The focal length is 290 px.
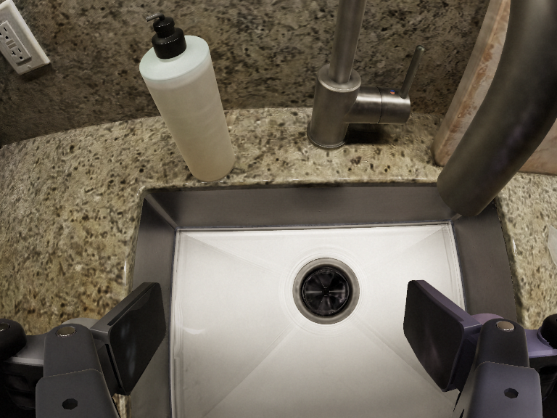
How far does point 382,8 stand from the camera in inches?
9.63

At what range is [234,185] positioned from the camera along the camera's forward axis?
0.36m

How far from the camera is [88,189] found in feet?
1.17

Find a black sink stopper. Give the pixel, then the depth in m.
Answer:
[328,280], 0.482 m

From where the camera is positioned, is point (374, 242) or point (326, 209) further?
point (374, 242)

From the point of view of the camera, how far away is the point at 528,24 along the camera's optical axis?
1.65 inches

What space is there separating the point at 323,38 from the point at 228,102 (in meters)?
0.16

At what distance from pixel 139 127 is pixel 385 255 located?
0.46 metres

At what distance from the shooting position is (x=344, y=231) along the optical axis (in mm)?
494

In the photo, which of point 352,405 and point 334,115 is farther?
point 352,405

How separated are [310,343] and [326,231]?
191 mm

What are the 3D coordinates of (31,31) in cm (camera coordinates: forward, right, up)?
(21.4, -30.4, 21.8)

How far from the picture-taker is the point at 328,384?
39.8 centimetres

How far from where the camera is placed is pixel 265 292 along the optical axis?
46.0 centimetres

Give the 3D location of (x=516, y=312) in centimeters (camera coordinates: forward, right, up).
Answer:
(29.8, 34.2, -14.9)

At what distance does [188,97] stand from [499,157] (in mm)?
221

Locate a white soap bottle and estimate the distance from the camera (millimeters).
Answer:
[178,91], 210 millimeters

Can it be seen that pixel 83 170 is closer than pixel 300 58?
No

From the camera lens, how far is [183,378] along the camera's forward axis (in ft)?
1.30
